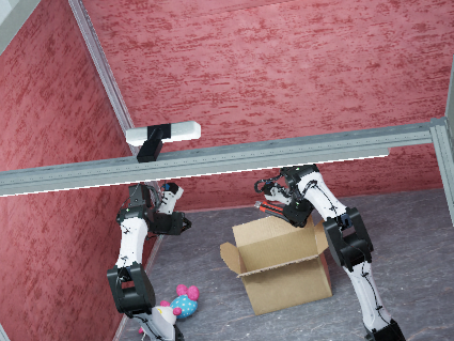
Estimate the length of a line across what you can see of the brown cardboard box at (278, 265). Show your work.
Actual size ≈ 26.6 cm
Endpoints: (267, 217), (289, 306)
Apparent size = √((289 − 267)² + (306 − 217)²) = 92 px
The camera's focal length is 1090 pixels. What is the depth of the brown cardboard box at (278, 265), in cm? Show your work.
Depth = focal length × actual size / apparent size = 1090 × 26.6 / 92 = 315.2 cm
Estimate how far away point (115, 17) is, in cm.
334.0
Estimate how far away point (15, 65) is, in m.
3.013
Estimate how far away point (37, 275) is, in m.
3.021
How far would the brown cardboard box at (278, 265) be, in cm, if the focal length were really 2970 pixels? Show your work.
Depth = focal length × actual size / apparent size = 2970 × 26.6 / 92 = 858.7 cm
